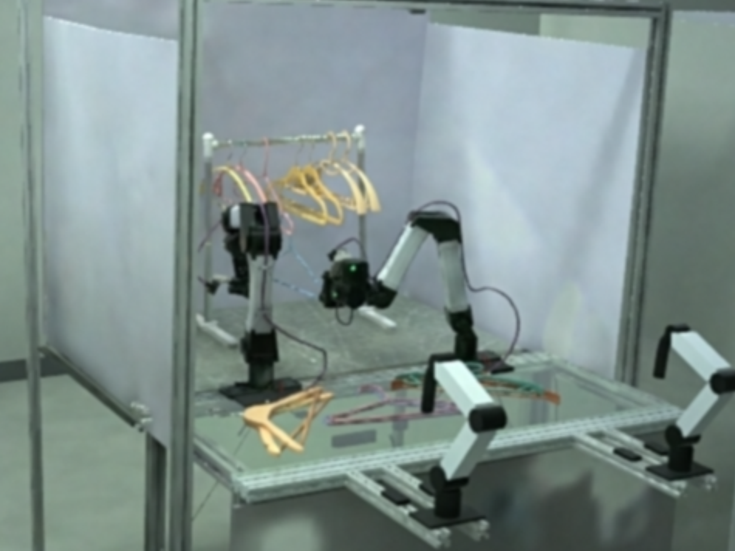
**Compute the depth of the wooden hangers at (257, 418) in camera coordinates.**
10.1 ft.

**At what distance from the camera does pixel (189, 171) appear?**
9.2 ft.

**Checking: how far is pixel (209, 161) from my camera right now?**
12.3 ft.

**what depth is the clothes rack at (225, 144) at**
12.3 ft.

